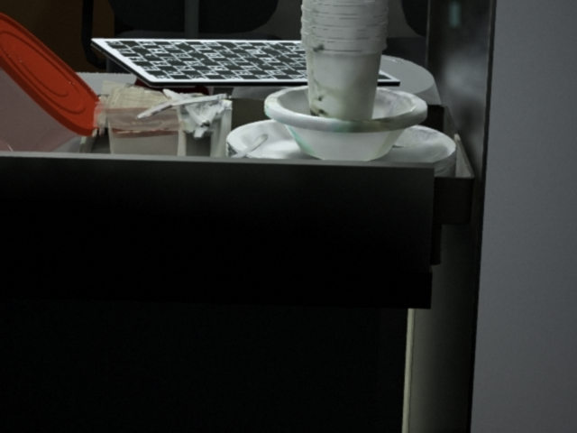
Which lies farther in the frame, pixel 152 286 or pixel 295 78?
pixel 295 78

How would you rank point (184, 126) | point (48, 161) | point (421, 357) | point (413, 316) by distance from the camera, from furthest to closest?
point (413, 316) → point (421, 357) → point (184, 126) → point (48, 161)

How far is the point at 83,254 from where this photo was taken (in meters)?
1.576

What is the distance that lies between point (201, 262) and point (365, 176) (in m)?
0.171

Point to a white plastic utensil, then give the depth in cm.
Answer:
(175, 102), 171.4 cm

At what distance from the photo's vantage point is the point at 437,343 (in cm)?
196.4

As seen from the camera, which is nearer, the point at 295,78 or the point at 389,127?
the point at 389,127

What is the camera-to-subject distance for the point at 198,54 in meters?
1.949

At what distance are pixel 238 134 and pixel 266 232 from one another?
6.23 inches

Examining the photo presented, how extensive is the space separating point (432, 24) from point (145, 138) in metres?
0.627

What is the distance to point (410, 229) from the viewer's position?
1.567 metres

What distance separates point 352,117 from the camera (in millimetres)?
1644

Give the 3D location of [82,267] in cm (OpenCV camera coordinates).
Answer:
(-18.9, 4.7, 157.9)

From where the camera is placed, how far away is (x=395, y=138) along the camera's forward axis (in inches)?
65.37

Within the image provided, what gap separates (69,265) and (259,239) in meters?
0.176

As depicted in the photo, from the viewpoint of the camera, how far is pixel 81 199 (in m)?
1.561

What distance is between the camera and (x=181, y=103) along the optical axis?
171.8 centimetres

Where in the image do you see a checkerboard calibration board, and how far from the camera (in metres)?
(198, 69), 1.875 metres

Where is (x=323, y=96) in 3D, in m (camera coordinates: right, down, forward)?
(0.033, -0.114, 1.640)
